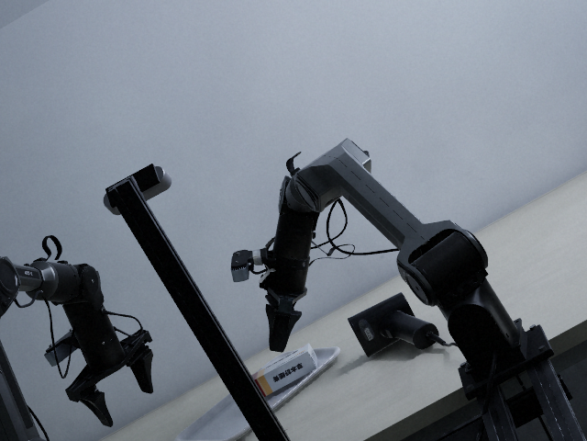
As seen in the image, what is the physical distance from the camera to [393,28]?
2.989 metres

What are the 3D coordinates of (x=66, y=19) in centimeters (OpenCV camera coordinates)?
(-37.9, -33.4, 298.6)

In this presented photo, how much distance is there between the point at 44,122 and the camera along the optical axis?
3024mm

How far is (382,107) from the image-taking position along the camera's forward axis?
3018mm

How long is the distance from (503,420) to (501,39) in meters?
1.003

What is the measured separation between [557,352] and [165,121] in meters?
0.920

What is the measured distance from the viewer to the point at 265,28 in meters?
2.989

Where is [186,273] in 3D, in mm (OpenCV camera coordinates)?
(-134, 66, 2243)

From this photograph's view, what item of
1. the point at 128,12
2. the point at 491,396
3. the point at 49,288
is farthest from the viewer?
the point at 128,12

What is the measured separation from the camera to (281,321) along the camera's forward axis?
9.032ft

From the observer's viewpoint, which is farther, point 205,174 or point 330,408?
point 205,174

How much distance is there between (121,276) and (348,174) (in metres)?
0.786

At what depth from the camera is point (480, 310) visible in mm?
2250

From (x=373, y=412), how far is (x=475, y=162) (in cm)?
68.8

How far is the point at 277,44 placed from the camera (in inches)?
117.91

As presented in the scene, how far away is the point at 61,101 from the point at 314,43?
43.6cm

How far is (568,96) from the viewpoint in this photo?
3.014m

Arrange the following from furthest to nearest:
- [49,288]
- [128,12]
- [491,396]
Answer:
[128,12], [49,288], [491,396]

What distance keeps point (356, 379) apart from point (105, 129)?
2.201 ft

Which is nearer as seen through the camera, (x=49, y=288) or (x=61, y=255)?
(x=49, y=288)

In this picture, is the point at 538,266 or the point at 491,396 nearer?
the point at 491,396

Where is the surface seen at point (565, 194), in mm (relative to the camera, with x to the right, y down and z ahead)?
(451, -43, 2978)

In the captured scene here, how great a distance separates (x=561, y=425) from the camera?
6.745ft
